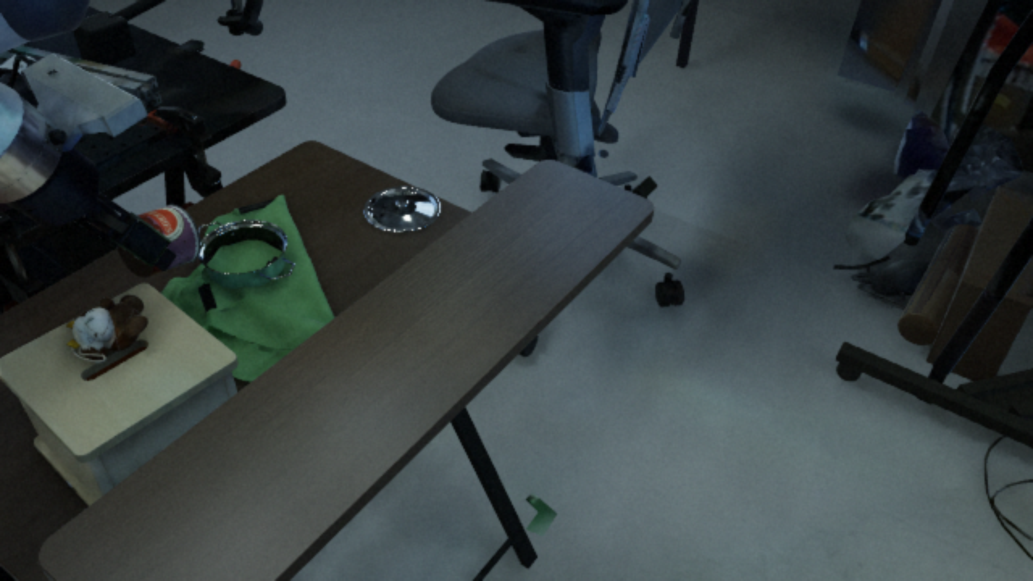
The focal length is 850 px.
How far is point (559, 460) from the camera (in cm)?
166.4
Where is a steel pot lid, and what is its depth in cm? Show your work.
Location: (415, 212)
Opposite edges: (364, 208), (440, 208)
Span in the image = 440 - 364 = 76 px
Physical span ≈ 9.7 cm
Depth = focal length · physical span / span in the image = 850 · 9.7 / 76 = 108.5 cm
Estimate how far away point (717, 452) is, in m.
1.685
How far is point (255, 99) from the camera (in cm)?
120.3
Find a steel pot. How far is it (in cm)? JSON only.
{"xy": [247, 231], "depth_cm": 101.2}
